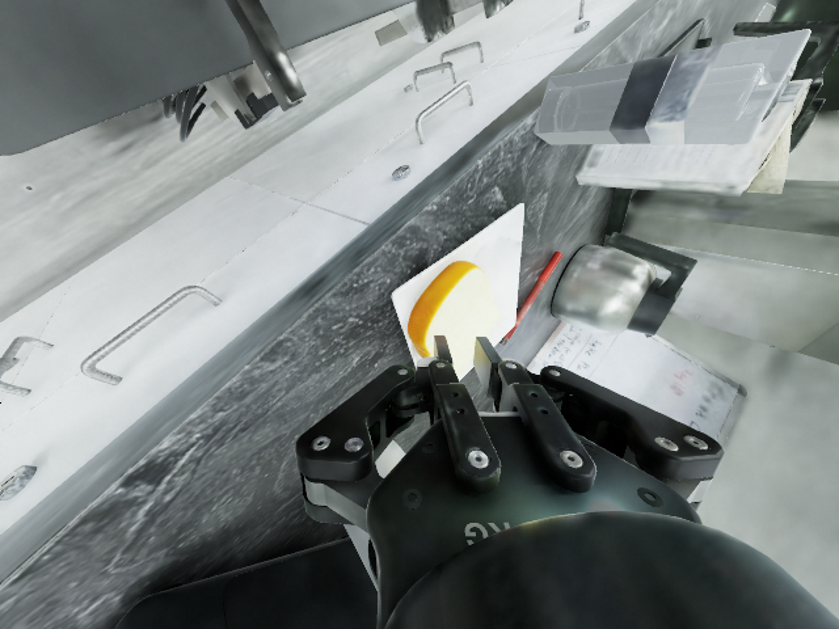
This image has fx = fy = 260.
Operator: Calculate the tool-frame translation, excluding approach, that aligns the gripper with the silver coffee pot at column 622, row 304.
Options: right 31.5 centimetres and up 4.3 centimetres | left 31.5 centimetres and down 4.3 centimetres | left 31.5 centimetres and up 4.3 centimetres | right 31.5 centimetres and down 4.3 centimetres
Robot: right 31.5 centimetres and down 4.3 centimetres
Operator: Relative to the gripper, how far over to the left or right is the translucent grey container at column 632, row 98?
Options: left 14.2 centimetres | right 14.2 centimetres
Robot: right 14.2 centimetres
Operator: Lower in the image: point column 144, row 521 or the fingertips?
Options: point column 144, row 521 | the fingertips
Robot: point column 144, row 521
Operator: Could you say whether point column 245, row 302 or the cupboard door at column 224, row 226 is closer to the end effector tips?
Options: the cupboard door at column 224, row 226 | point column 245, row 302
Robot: point column 245, row 302
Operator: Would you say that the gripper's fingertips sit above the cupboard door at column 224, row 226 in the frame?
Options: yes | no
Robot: no
